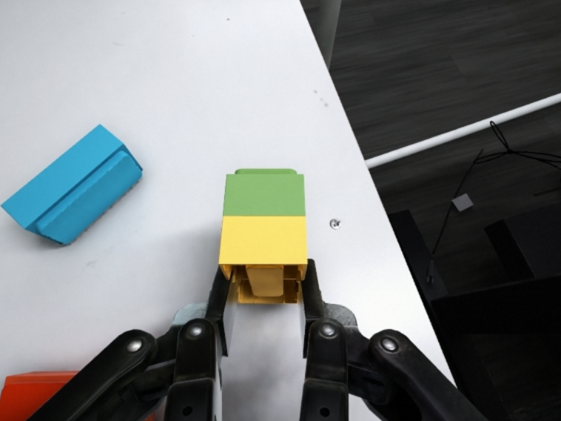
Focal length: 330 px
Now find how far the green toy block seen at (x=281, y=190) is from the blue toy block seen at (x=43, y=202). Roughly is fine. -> 5 inches.
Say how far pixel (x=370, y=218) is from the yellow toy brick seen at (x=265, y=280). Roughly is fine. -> 4 inches.
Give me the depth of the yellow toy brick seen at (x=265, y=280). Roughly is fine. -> 6 inches.
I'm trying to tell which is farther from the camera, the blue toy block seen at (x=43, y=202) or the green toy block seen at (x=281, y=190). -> The blue toy block.
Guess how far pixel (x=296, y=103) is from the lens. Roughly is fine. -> 9 inches.
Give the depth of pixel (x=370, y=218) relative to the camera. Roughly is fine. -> 8 inches.
